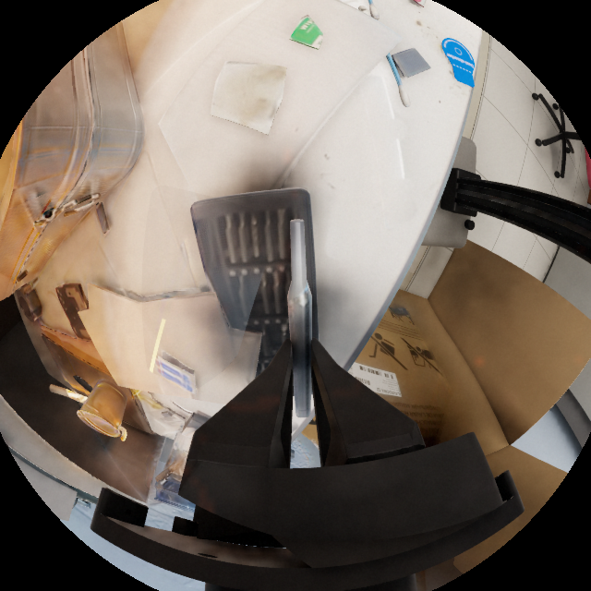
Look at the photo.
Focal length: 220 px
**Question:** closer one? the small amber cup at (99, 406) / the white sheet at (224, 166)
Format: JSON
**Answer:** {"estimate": "white sheet"}

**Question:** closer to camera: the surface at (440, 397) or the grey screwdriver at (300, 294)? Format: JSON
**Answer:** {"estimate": "grey screwdriver at (300, 294)"}

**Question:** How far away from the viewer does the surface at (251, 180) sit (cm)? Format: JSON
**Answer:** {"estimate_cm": 11}

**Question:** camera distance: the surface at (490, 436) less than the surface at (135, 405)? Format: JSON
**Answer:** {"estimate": false}

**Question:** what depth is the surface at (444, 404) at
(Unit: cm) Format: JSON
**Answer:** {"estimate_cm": 49}

